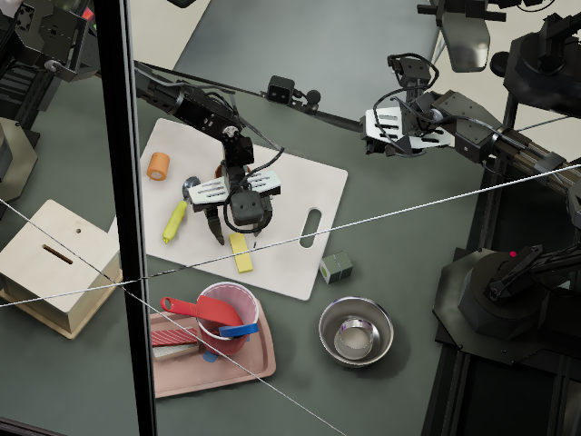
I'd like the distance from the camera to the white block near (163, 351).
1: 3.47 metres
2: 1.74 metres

2

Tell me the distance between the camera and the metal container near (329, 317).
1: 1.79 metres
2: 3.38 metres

1

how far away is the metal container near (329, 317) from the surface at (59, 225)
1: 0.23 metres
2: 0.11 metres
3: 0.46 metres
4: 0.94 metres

3

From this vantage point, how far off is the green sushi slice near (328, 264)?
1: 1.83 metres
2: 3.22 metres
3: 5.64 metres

1

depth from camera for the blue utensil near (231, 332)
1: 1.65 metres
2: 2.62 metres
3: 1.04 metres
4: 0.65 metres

1

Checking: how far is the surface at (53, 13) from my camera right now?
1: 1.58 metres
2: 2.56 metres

1

